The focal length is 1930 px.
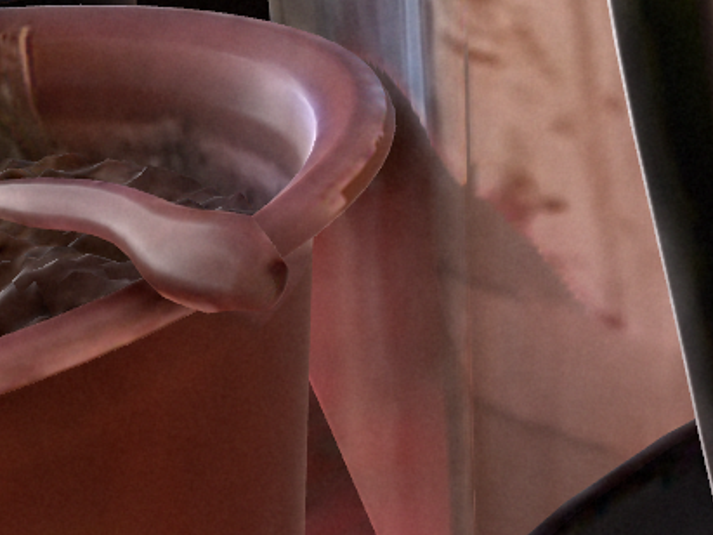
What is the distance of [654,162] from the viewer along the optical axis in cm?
8.2

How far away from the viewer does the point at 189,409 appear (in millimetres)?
259

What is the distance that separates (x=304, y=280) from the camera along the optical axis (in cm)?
28.9

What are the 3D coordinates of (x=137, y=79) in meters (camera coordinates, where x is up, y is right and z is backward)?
(0.034, -0.040, -0.356)

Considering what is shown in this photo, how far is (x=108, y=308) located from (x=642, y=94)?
15.5 cm

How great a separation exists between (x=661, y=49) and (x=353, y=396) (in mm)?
323

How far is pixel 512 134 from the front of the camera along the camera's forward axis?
0.292m

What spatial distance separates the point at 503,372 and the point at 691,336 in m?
0.222

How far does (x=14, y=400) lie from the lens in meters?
0.236

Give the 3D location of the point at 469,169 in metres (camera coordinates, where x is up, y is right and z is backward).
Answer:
(0.015, 0.017, -0.292)

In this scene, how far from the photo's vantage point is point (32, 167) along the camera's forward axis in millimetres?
364

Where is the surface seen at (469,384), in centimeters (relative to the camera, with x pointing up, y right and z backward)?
(-1.8, 1.8, -30.2)

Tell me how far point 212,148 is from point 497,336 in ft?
0.230

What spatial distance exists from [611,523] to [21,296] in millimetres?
186

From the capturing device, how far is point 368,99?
290mm

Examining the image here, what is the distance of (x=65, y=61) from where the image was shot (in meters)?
0.365

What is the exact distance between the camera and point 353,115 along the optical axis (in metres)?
0.283
